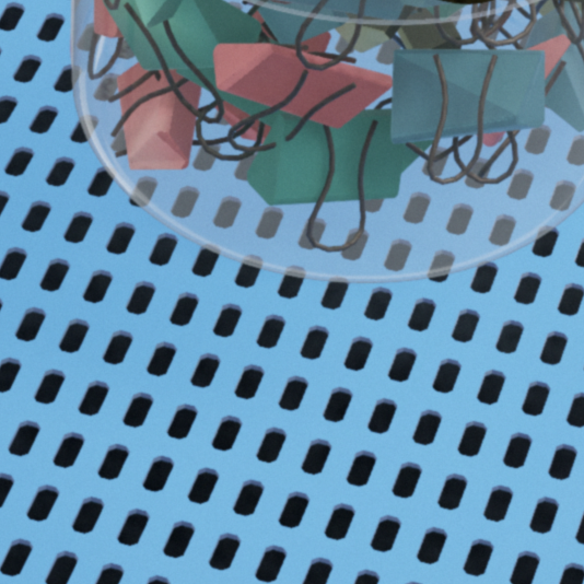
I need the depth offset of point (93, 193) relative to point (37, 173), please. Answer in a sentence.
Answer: The camera's distance to point (93, 193) is greater than its distance to point (37, 173) by 141 millimeters.
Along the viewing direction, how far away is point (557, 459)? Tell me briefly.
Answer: Point (557, 459) appears at a camera distance of 801 millimeters.
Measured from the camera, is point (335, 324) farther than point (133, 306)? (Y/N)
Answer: N
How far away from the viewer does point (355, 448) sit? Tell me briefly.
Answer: Point (355, 448) is at a depth of 665 millimeters.
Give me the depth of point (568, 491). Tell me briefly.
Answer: By my estimate, point (568, 491) is 661 millimeters from the camera.
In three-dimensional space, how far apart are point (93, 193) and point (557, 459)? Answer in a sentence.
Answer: The direct distance between point (93, 193) and point (557, 459) works out to 114 millimeters.
